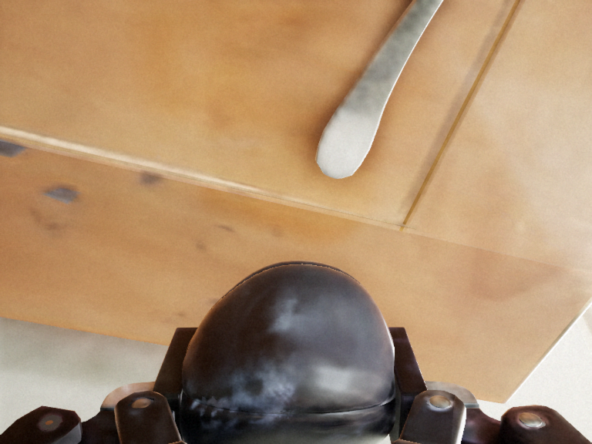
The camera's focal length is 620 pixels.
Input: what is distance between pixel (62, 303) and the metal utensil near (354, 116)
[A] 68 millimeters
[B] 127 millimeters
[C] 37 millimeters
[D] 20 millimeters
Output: [B] 127 millimeters
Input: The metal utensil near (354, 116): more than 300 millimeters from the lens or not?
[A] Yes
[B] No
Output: [B] No
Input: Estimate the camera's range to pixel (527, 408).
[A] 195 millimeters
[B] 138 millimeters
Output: [B] 138 millimeters
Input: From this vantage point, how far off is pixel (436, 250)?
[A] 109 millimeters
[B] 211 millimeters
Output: [B] 211 millimeters
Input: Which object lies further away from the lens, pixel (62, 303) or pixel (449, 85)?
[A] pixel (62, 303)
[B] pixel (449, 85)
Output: [A] pixel (62, 303)
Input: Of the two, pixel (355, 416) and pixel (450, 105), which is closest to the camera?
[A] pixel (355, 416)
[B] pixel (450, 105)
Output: [A] pixel (355, 416)
